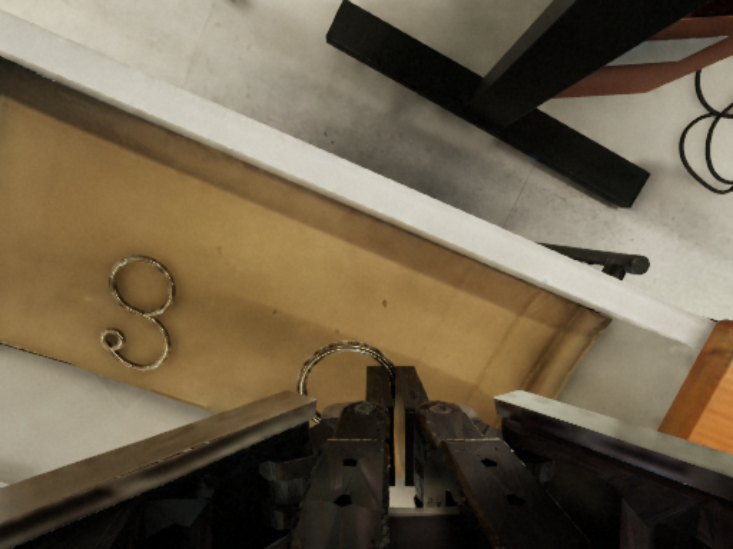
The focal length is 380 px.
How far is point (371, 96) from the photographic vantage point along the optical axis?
66.7cm

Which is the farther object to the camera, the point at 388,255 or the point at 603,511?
the point at 388,255

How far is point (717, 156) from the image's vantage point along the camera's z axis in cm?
69.9

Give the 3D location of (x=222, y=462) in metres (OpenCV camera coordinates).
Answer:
(-0.026, 0.034, 0.069)

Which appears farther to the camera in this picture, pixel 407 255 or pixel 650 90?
pixel 650 90

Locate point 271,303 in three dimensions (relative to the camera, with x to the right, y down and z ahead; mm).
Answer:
(-54, 17, 218)

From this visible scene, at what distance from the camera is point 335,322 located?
22.1 centimetres

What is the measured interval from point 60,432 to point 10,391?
4.0 cm

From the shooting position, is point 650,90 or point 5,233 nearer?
point 5,233

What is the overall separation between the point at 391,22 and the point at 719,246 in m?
0.73

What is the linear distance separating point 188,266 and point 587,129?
28.75 inches

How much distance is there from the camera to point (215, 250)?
0.21 meters

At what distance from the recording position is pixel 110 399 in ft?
0.72

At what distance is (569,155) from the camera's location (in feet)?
2.20

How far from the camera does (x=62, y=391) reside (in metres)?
0.21

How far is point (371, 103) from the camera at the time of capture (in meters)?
0.67

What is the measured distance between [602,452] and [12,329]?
0.29 metres

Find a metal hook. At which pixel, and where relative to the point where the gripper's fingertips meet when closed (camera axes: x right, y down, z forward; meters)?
[312,360], offset (-0.026, -0.013, -0.006)
